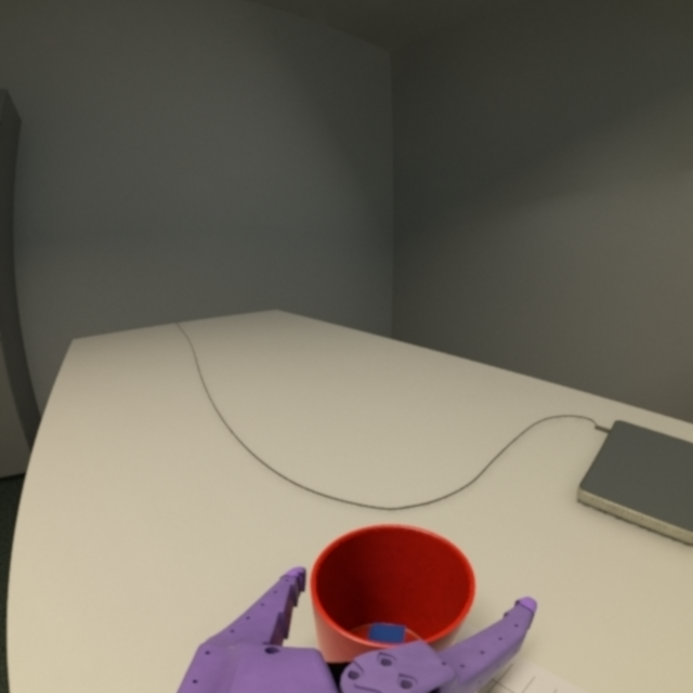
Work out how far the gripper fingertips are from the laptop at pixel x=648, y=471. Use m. Roughly 0.357 metres.
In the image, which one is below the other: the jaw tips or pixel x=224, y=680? In the image, pixel x=224, y=680 is below the jaw tips.
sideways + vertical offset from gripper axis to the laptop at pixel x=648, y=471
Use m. It's 0.334 metres right and 0.033 metres down.
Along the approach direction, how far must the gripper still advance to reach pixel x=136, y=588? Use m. 0.037 metres in the pointing direction.
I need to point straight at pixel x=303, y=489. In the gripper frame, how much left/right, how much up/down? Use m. The alignment correction needed for pixel x=303, y=489 in the tool frame is 0.035 metres left and 0.036 metres down.
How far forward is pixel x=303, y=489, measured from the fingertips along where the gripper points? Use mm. It's 176 millimetres.
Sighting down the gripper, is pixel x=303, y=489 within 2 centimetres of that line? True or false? false
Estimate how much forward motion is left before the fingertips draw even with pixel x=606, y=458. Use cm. Around 16.3 centimetres to go.
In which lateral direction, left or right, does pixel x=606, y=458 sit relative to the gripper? Should be right.
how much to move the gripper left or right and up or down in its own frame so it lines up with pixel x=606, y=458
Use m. It's 0.298 metres right and 0.023 metres down in the gripper's frame.
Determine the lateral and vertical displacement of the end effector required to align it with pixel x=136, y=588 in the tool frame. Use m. Aligning the claw with pixel x=136, y=588 in the gripper's frame takes 0.146 metres left and 0.070 metres down.
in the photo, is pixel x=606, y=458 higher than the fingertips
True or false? True.
